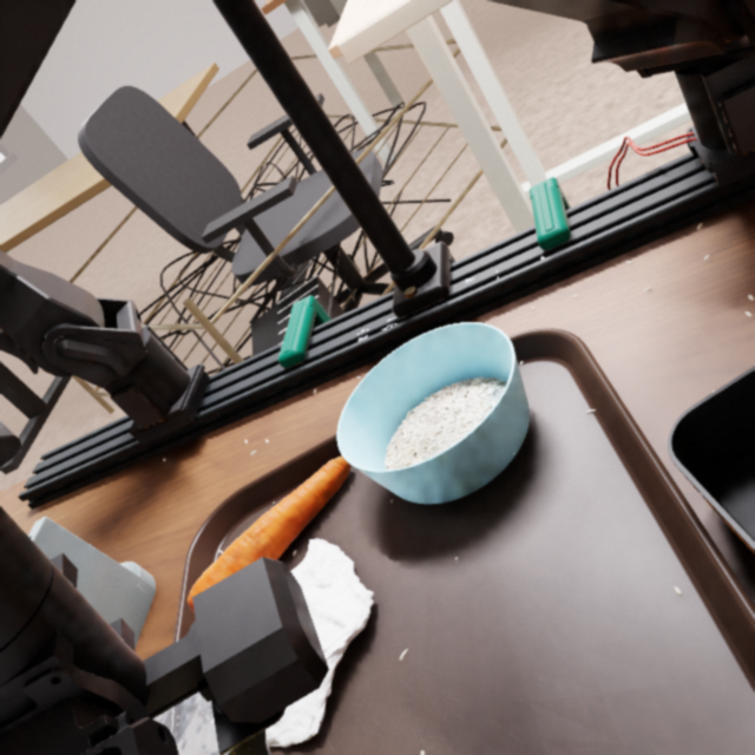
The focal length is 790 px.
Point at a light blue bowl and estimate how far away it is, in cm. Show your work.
Location: (369, 435)
Edges: (375, 481), (512, 344)
Span in the image = √((512 − 375)² + (481 − 344)²) = 194 px
True span ≈ 11.4 cm
Depth = focal length × true span / span in the image = 790 × 11.4 / 194 = 46.4 cm
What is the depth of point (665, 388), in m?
0.436
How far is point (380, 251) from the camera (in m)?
0.596
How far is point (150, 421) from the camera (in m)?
0.670
